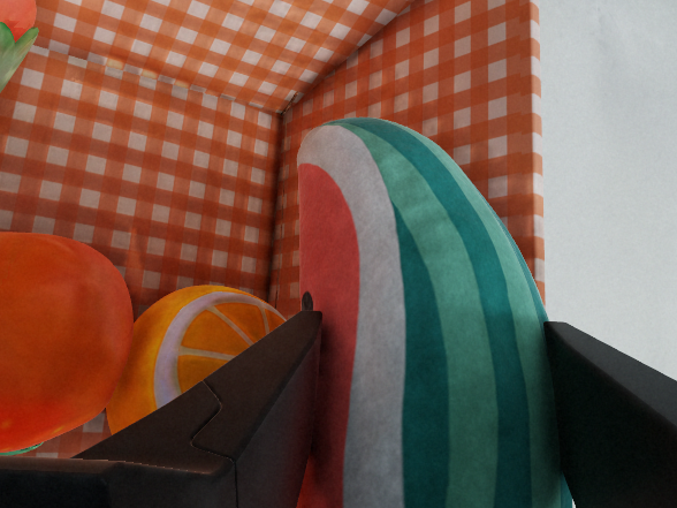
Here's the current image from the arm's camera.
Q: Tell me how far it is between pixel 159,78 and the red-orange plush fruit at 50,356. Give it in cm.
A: 10.5
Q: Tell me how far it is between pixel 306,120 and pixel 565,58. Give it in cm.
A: 19.8
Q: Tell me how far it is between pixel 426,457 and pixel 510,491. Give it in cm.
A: 1.4
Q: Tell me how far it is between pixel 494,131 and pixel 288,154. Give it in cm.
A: 8.3
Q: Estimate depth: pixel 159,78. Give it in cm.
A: 19.1
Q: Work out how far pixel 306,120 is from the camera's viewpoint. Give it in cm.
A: 20.3
